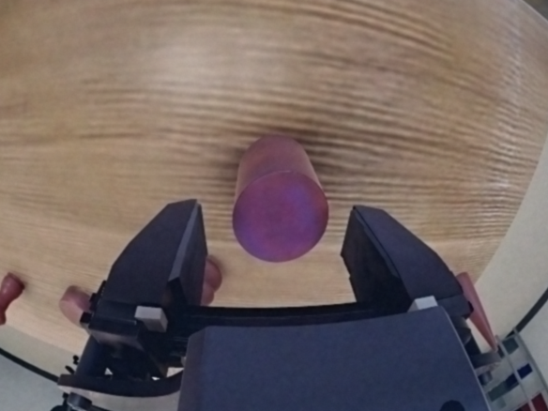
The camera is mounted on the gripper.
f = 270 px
Say the depth of the tall red cylinder at [294, 221]. In metres, please. Answer: Its depth is about 0.100 m.
Depth of point [478, 236] from the viewer (metres)? Answer: 0.171 m from the camera.
Which one is farther, camera-wise: point [4, 290] or point [359, 132]? Answer: Point [4, 290] sits farther back.
Distance of point [19, 3] from the lens (metres)? Answer: I'd estimate 0.067 m.
